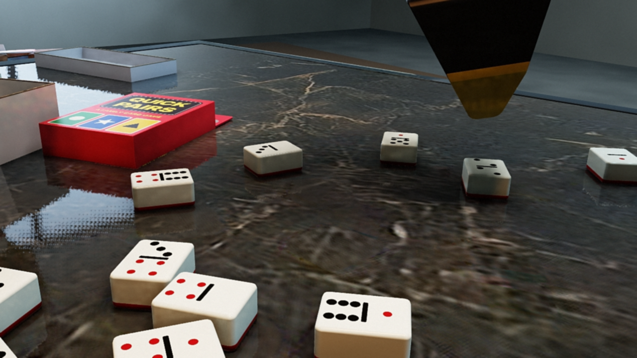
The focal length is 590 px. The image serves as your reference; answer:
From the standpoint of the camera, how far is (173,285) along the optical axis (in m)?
0.196

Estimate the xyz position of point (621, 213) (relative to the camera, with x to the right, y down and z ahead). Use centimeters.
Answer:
(15.2, 1.7, 29.5)

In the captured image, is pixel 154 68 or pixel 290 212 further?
pixel 154 68

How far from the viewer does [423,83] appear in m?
0.598

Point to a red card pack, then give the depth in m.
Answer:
[126,122], 0.359 m

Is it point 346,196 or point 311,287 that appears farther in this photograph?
point 346,196

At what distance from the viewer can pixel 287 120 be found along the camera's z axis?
45.1 cm

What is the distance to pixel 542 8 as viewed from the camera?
246 mm

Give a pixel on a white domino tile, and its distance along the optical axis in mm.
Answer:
(625, 173), 330 mm

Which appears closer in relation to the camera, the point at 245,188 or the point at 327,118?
the point at 245,188

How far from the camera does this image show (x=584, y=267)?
0.792 ft

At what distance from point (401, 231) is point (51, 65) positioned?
19.77 inches

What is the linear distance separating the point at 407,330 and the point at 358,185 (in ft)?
0.508

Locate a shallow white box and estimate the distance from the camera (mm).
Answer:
(123, 64), 657 mm

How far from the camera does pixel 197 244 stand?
0.829 ft

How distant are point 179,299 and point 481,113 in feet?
0.566

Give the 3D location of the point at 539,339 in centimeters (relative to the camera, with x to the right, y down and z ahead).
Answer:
(7.3, 5.3, 19.4)

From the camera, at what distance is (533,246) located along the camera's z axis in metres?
0.258

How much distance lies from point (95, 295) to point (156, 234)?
0.051m

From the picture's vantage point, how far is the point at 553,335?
0.644 ft
